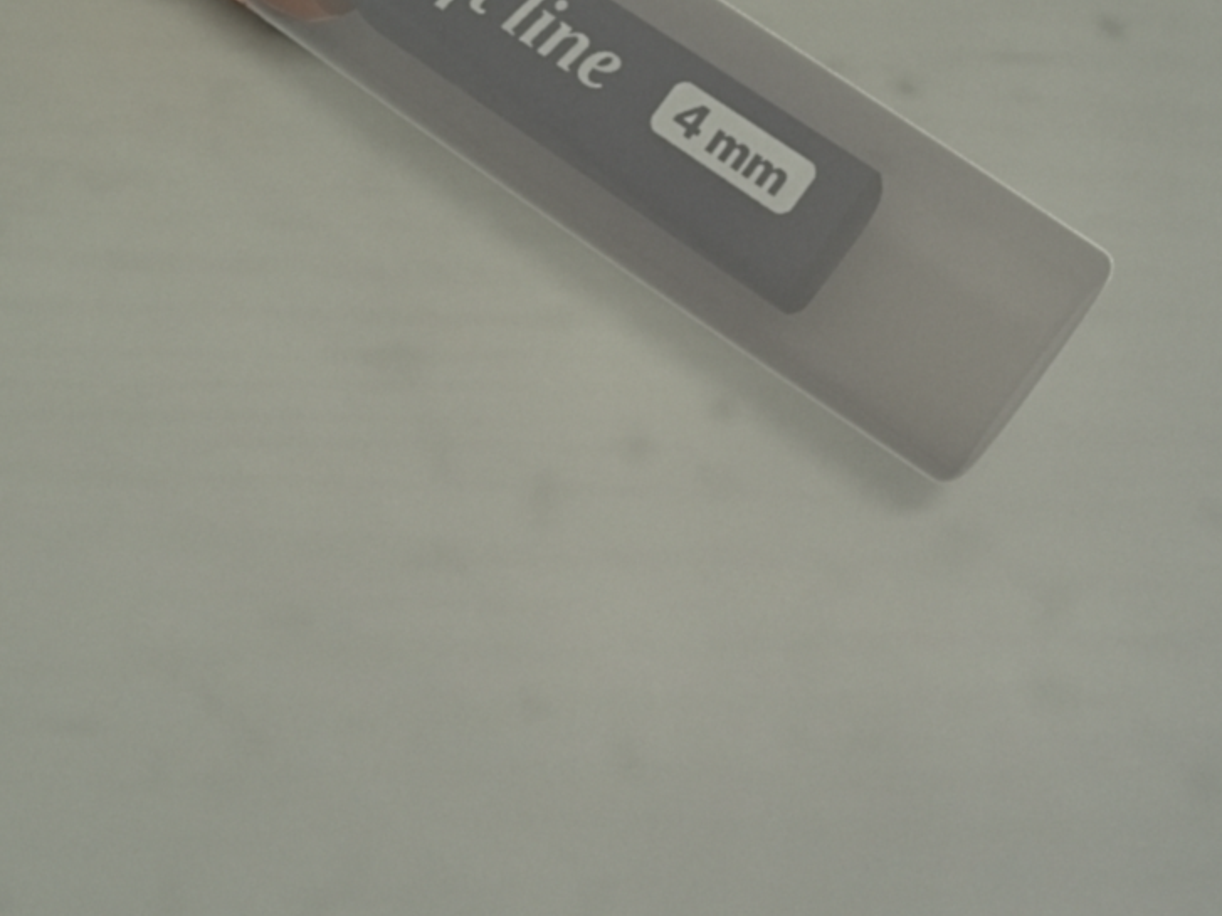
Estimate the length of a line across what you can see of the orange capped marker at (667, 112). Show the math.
Real size ≈ 2.4 cm
Endpoints: (581, 241), (736, 10)
Apparent size = sqrt((736 - 581)^2 + (241 - 10)^2) = 278 px
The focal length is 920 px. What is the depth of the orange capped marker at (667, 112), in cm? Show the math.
Distance = focal length * real size / apparent size = 920 * 2.4 / 278 = 7.9 cm
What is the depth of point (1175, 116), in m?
0.098
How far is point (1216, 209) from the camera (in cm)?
9.4
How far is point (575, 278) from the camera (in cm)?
8.9
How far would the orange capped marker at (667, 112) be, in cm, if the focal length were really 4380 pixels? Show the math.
Distance = focal length * real size / apparent size = 4380 * 2.4 / 278 = 37.8 cm
